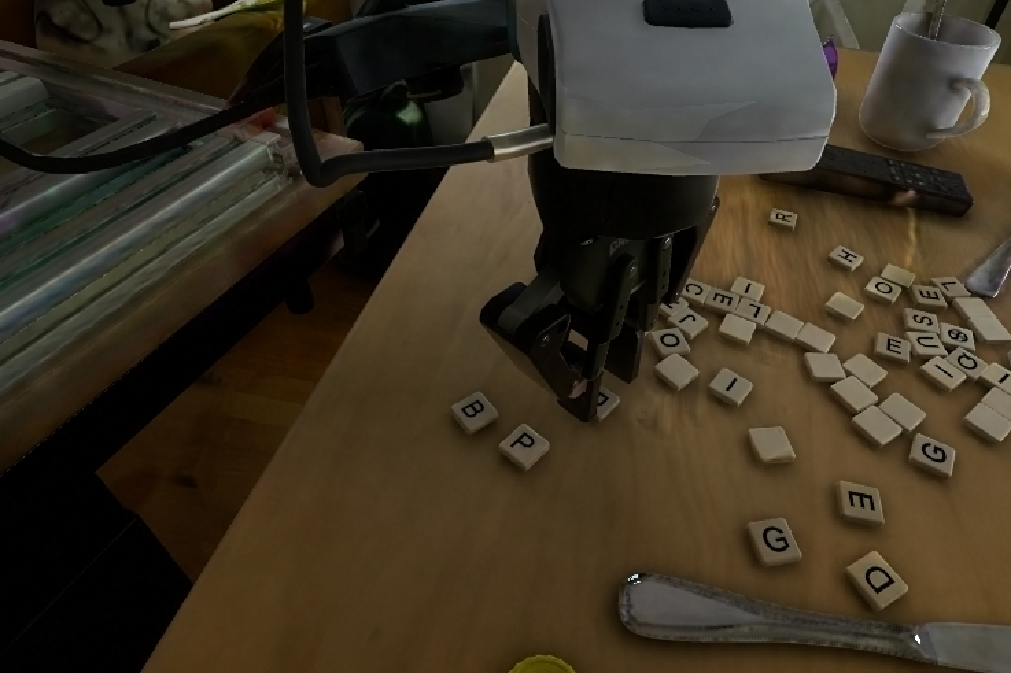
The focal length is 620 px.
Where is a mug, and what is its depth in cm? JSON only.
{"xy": [949, 65], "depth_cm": 49.7}
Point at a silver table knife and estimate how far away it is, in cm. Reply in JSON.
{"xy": [712, 610], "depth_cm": 25.1}
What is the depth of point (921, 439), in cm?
32.2
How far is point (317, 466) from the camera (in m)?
0.301
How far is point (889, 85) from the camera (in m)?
0.533
